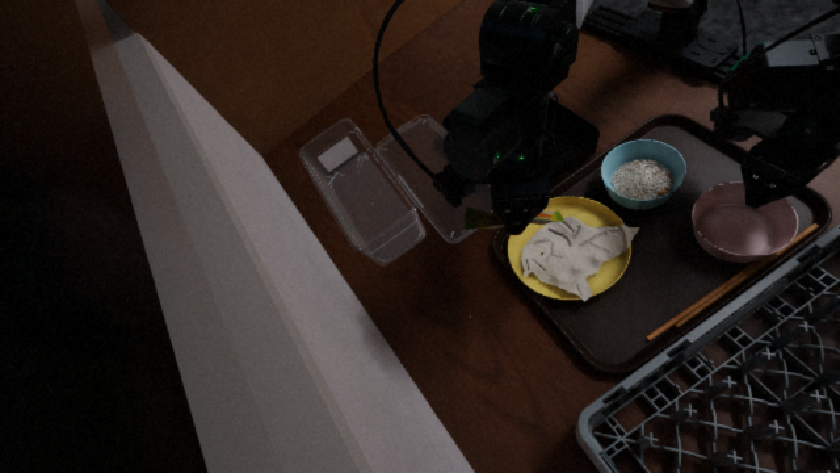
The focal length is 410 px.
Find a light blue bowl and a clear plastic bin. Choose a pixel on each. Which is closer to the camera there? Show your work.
Light blue bowl: pixel (663, 158), depth ≈ 67.9 cm
Clear plastic bin: pixel (344, 159), depth ≈ 94.1 cm
Depths: 67.9 < 94.1
Answer: light blue bowl
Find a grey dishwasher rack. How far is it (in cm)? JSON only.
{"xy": [668, 356], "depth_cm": 47.9}
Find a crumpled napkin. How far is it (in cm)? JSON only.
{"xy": [578, 251], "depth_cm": 66.0}
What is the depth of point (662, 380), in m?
0.556
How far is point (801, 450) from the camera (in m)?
0.479
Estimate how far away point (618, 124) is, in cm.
77.0
